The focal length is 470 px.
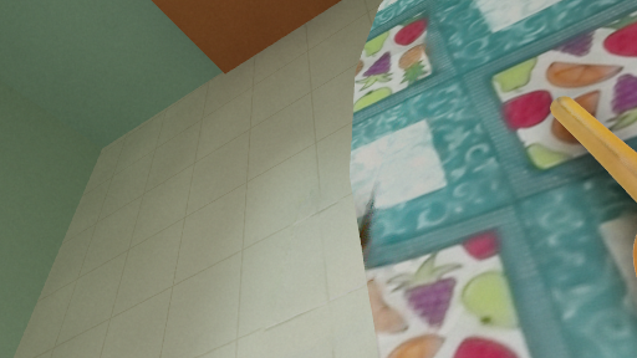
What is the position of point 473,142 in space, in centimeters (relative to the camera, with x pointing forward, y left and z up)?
(24.4, -9.0, 2.0)

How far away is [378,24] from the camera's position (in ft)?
1.248

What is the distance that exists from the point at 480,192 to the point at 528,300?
0.206 feet

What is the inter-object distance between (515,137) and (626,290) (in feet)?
0.318

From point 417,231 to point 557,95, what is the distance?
102 mm

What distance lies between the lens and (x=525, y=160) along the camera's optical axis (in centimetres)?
21.6

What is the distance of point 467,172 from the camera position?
235 mm

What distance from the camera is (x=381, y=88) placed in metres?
0.326

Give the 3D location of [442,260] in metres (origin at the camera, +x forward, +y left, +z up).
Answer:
(0.213, -0.064, -0.039)

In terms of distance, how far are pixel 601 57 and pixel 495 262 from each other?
124 millimetres

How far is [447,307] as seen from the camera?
197 mm

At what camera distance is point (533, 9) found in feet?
0.911

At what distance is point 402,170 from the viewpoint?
26.5 cm

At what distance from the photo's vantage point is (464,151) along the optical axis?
24.4 centimetres

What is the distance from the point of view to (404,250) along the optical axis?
0.230 m

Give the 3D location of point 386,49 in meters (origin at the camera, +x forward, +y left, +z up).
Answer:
(0.352, -0.060, 0.097)

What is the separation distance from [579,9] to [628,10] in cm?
2.8
